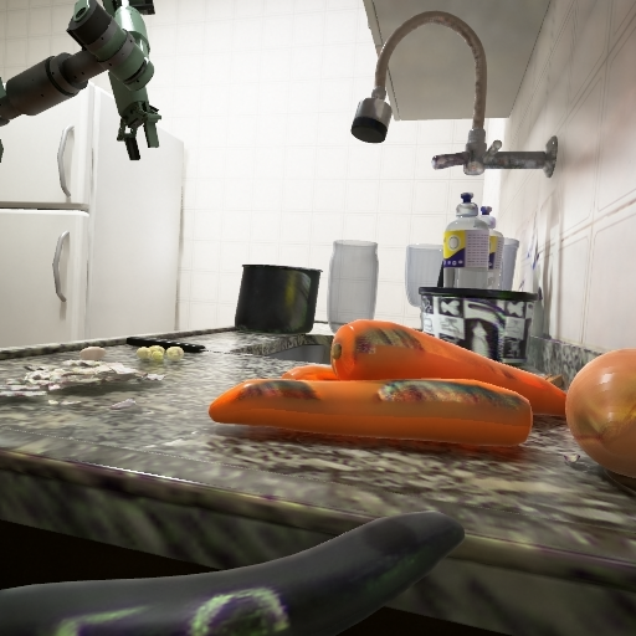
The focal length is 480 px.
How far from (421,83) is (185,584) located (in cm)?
118.1

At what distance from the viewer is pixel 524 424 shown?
248mm

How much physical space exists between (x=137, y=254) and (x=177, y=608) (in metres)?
2.132

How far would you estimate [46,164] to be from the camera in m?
1.752

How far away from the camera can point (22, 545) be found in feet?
0.687

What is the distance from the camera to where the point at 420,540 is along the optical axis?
106 mm

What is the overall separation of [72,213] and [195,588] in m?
1.902

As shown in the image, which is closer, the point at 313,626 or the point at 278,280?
the point at 313,626

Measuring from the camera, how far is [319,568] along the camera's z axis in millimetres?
97

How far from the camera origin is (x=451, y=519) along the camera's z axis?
12.0 centimetres

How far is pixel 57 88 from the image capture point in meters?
0.897

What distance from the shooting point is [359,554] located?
101 mm

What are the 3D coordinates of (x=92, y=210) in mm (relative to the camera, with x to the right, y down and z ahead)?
(-842, -401, 1784)

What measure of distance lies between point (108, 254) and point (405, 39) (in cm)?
141.8

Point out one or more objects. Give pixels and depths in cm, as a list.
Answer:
- orange carrot (468,401): 25.1 cm
- clear glass container (342,304): 93.9 cm
- knife (189,347): 55.1 cm
- large black pot (267,290): 86.1 cm
- clear detergent bottle (466,249): 64.6 cm

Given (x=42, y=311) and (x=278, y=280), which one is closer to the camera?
(x=278, y=280)

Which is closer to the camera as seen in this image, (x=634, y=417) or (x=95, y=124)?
(x=634, y=417)

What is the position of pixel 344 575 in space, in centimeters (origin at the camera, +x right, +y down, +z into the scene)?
(0.5, 5.1, 9.5)
